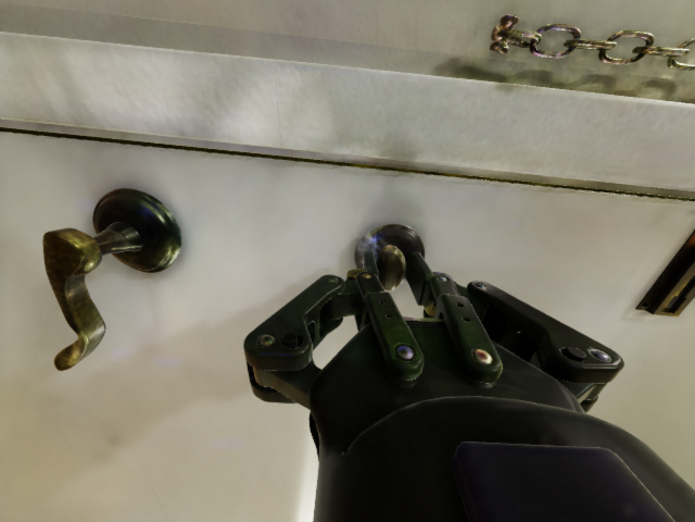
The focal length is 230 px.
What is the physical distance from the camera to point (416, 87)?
0.127m

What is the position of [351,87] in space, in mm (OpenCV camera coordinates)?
(2, -97, 128)

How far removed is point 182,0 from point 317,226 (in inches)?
5.78

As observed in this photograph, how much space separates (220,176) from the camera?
0.166 m

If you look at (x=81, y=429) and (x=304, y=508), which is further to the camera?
(x=304, y=508)

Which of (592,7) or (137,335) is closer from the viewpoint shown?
(592,7)

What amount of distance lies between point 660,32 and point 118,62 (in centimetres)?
30.1

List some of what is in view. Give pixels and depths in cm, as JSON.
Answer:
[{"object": "door chain link", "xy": [502, 32], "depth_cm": 11.8}]

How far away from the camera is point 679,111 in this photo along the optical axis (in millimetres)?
127

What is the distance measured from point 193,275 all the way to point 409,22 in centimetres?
23.7

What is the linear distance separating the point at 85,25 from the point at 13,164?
118mm

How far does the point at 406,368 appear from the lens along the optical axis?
6.8cm

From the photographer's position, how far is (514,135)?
0.448 feet

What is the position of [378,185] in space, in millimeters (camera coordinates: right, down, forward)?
(22, -54, 165)

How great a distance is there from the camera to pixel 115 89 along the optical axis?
13.4cm

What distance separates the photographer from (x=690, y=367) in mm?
224

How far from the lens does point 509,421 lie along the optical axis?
0.037 m

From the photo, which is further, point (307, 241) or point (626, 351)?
point (626, 351)
